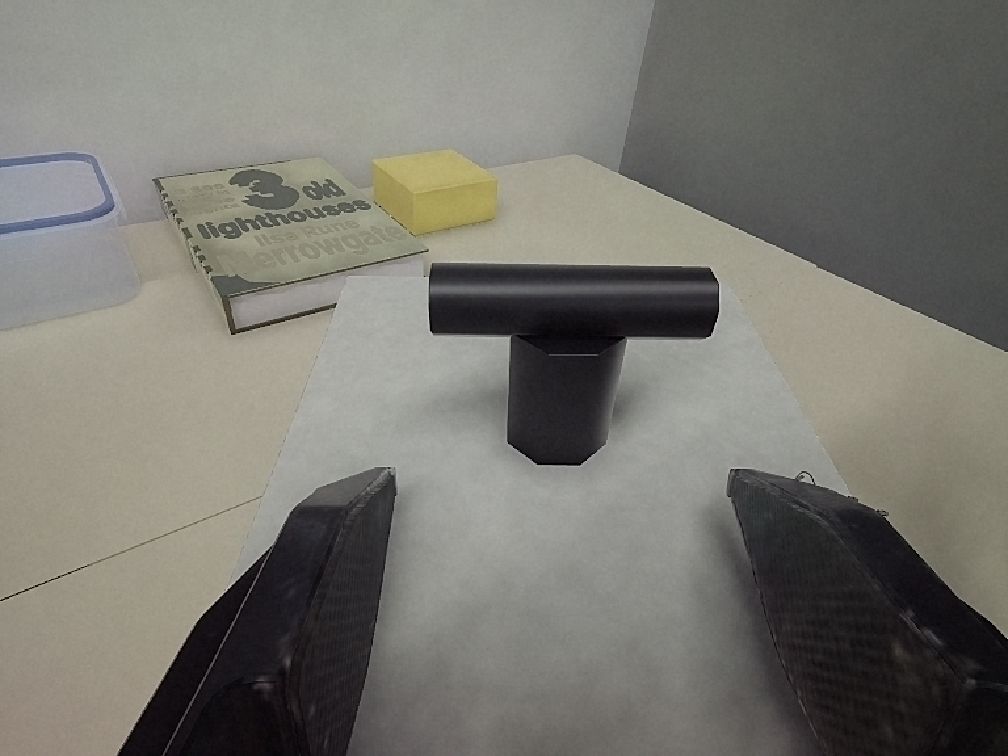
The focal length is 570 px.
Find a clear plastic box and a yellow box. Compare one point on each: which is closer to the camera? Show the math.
Clear plastic box: at (75, 267), depth ≈ 41.0 cm
Yellow box: at (415, 188), depth ≈ 54.9 cm
Compare the depths: 41.0 < 54.9
Closer: clear plastic box
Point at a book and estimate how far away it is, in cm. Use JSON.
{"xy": [286, 243], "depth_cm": 47.0}
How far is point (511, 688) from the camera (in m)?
0.088
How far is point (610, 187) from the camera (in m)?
0.721
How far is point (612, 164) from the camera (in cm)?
91.4
